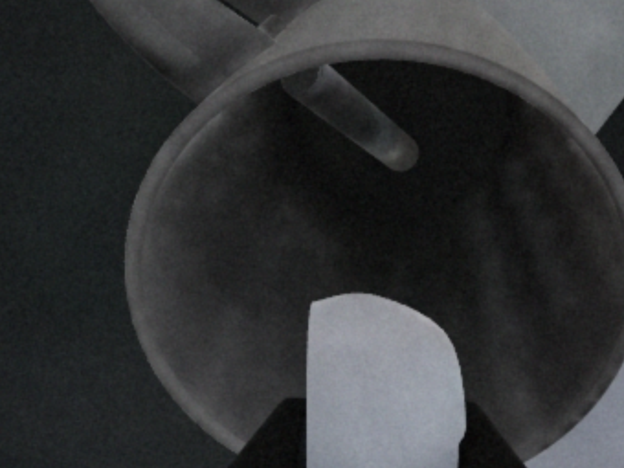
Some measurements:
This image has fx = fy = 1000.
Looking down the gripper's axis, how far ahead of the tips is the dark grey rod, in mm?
~95 mm
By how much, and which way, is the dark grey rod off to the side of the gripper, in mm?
left by 9 mm
